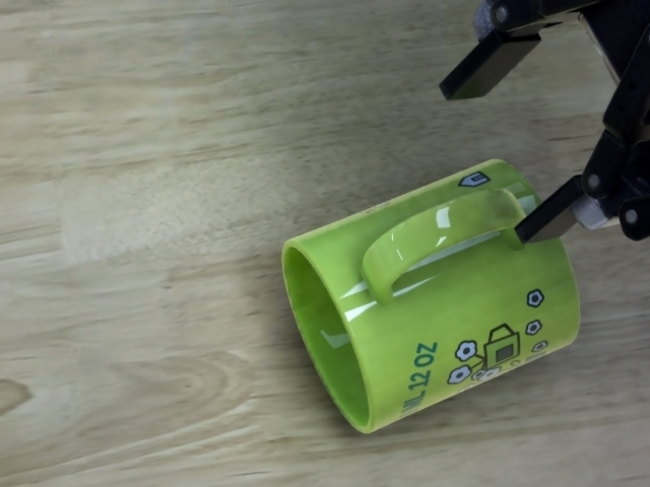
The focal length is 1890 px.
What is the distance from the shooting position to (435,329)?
73.8 centimetres

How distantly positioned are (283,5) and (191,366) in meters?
0.205

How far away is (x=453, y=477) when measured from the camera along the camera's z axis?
78.3 centimetres

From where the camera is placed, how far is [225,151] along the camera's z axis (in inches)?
34.43

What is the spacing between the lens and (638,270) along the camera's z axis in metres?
0.837

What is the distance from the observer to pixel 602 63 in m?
0.900

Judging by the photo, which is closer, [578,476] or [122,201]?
[578,476]

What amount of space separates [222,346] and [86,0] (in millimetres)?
209

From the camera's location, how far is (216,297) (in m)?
0.831

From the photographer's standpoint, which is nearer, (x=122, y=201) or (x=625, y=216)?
(x=625, y=216)

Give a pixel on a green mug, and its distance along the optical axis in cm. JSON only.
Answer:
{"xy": [447, 249], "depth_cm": 74.3}

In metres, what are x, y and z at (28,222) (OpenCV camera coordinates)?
(-0.134, -0.009, 0.854)

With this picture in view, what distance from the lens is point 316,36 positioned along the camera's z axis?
91.1 centimetres

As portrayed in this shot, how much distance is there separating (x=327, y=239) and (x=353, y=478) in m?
0.104

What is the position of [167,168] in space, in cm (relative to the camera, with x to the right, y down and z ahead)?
(-7.3, -3.4, 87.0)

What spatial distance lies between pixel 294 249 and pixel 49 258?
130 mm

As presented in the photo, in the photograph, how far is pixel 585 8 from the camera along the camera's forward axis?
0.635 meters

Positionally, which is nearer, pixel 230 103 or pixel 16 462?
pixel 16 462
